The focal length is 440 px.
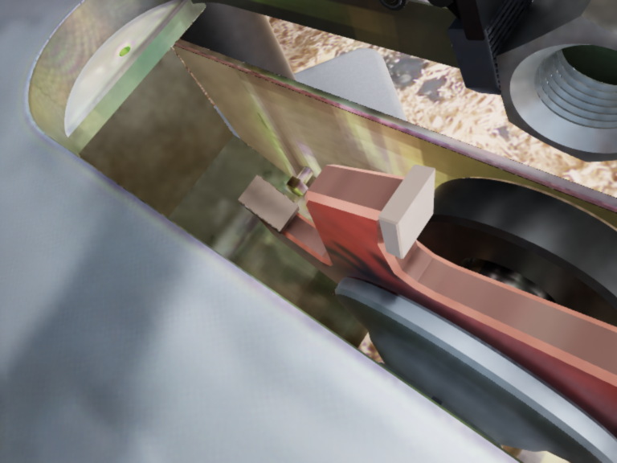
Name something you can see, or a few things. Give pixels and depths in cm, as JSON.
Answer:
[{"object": "grey disc", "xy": [522, 398], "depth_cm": 8.7}]

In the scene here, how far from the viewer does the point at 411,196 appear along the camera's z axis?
0.06 m

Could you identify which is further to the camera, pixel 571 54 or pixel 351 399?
pixel 571 54

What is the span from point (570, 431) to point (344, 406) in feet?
0.15

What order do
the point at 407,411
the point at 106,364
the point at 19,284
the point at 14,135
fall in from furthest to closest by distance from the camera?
the point at 14,135
the point at 19,284
the point at 106,364
the point at 407,411

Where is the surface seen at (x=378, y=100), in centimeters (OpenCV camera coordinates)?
(15.5, -28.7, 97.0)

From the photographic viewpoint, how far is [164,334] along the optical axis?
10.4 cm

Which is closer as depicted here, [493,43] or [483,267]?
[493,43]

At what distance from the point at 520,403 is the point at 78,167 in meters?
0.14

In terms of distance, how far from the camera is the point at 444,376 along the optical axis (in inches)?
4.09

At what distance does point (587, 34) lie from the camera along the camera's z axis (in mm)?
73

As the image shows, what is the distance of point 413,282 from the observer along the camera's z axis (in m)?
0.09

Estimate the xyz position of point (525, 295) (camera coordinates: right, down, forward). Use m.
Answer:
(0.040, 0.012, 0.081)

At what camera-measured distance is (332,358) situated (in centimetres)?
8.9

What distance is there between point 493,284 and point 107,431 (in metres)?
0.09

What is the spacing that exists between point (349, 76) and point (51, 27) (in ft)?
2.99

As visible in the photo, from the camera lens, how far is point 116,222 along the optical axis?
0.12 metres

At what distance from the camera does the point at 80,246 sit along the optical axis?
0.410 ft
